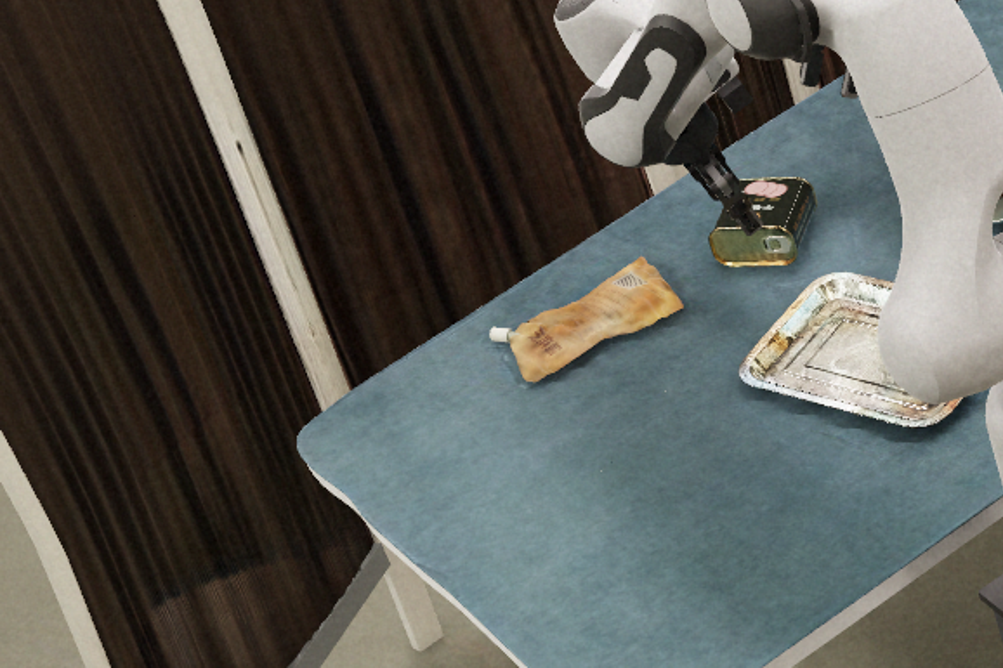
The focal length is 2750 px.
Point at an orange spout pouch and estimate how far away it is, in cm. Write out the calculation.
Location: (615, 306)
Endpoints: (517, 358), (664, 281)
Span in pixels = sqrt((664 - 517)^2 + (358 - 281)^2) = 166 px
True span ≈ 18.3 cm
Depth = focal length * true span / span in pixels = 2750 * 18.3 / 166 = 303.2 cm
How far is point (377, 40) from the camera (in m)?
3.254
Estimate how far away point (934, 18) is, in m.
2.238
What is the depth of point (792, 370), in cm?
286.0
